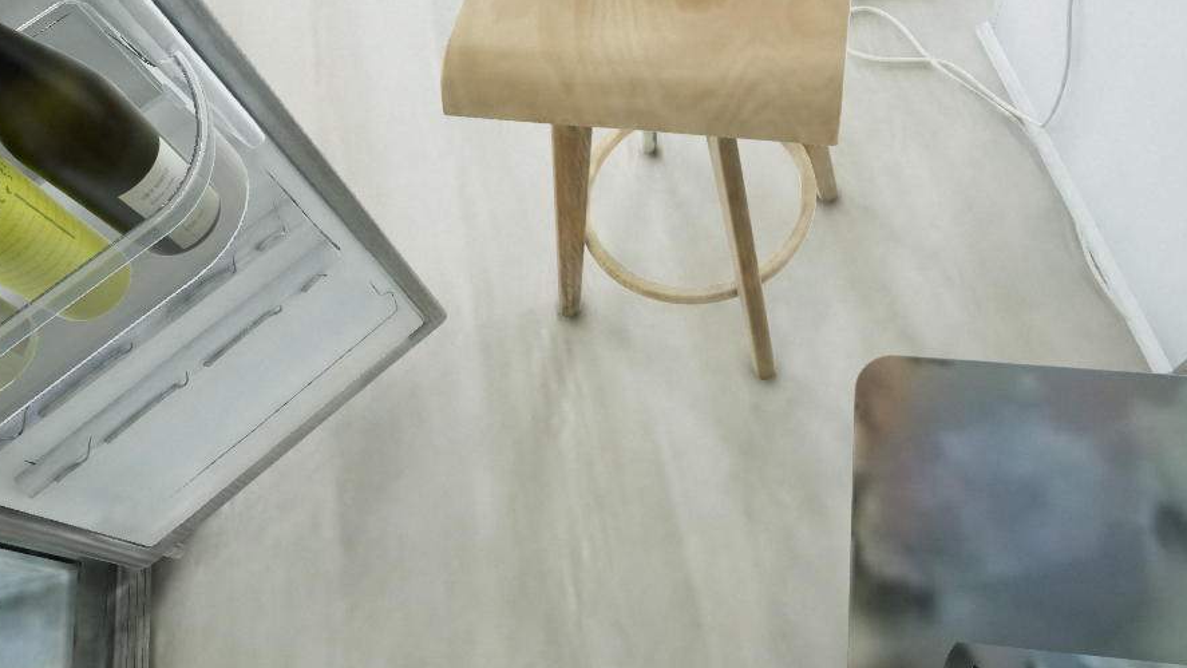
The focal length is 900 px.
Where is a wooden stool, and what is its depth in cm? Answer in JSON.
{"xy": [647, 48], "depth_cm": 78.0}
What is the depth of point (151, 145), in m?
0.611
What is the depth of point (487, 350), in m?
1.325
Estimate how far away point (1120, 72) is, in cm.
112.5
